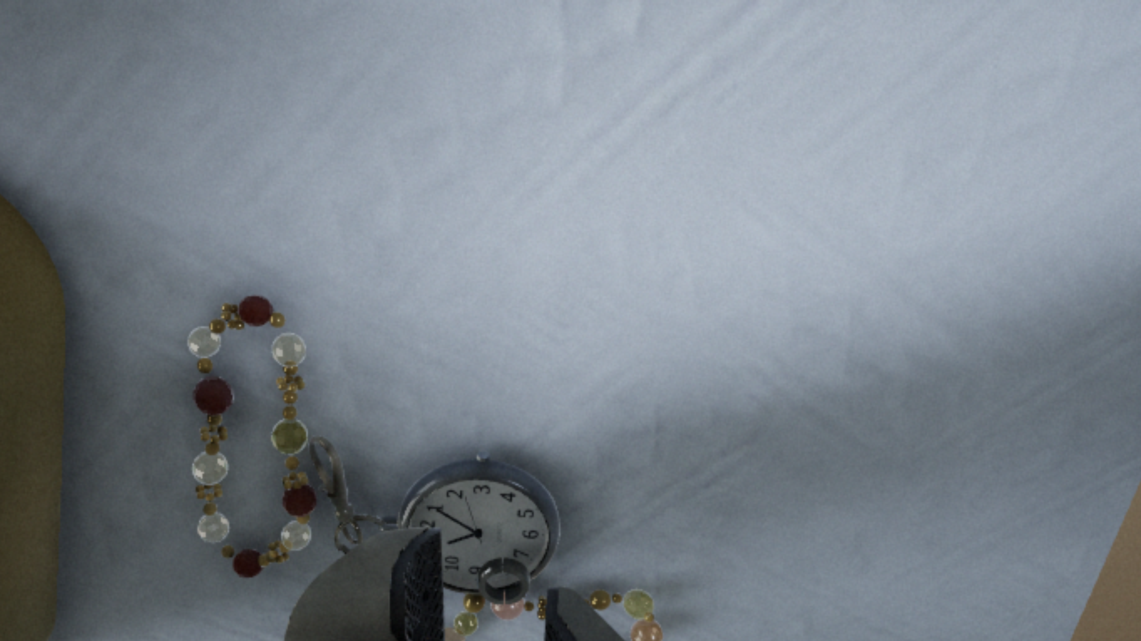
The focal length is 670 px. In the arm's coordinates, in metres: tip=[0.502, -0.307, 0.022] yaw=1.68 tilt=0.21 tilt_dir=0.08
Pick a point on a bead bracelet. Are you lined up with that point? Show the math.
Bead bracelet: at (651, 638)
Going straight down, the gripper lands at: (497, 562)
Gap right in the picture: about 0.042 m
Gap up in the picture: about -0.024 m
Picture right, in the arm's axes = (cos(yaw), sin(yaw)) = (cos(1.68), sin(1.68)) = (-0.109, 0.994)
Picture up, in the arm's axes = (-sin(yaw), cos(yaw)) = (-0.994, -0.109)
Move = gap right * picture right + gap up * picture up = 0.042 * (-0.109, 0.994) + (-0.024) * (-0.994, -0.109) = (0.019, 0.044) m
Target = tip + move = (0.502, -0.307) + (0.019, 0.044) = (0.521, -0.263) m
Length of the move = sqrt(0.019^2 + 0.044^2) = 0.048 m
Lined up (within 0.02 m)? 0.048 >= 0.02, so no
